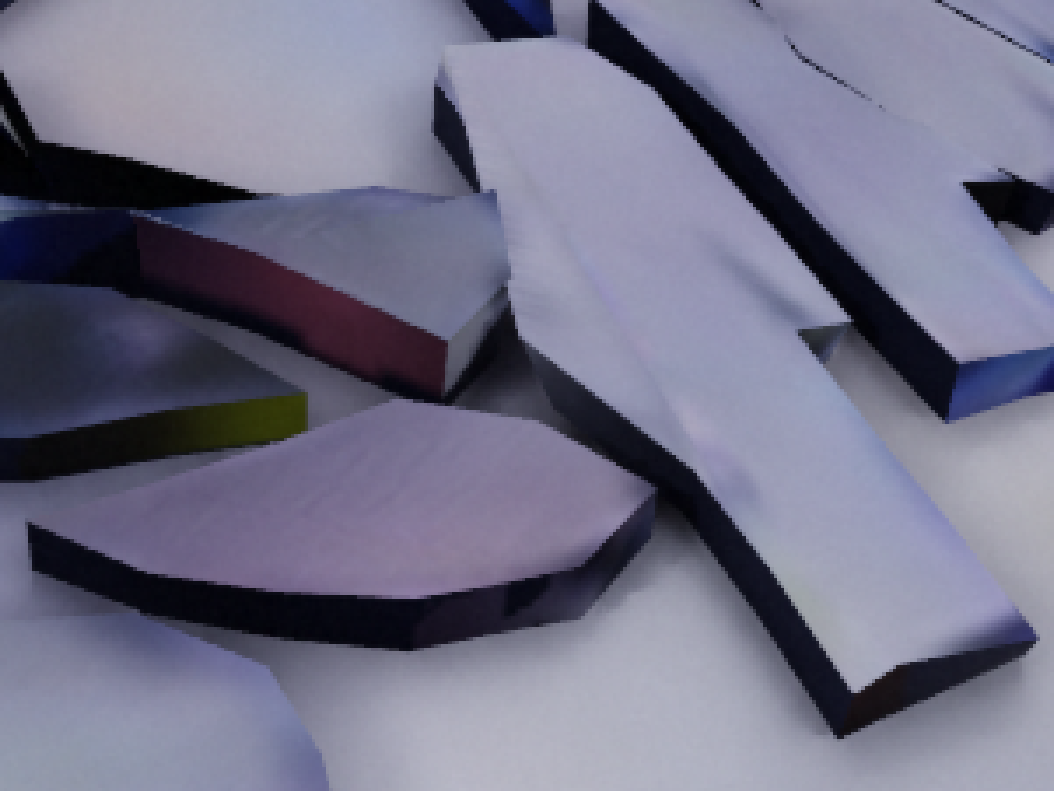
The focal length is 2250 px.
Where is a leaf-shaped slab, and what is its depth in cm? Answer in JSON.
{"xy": [355, 568], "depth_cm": 61.3}
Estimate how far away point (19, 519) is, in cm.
63.8
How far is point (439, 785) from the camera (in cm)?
59.5
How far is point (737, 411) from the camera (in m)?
0.659
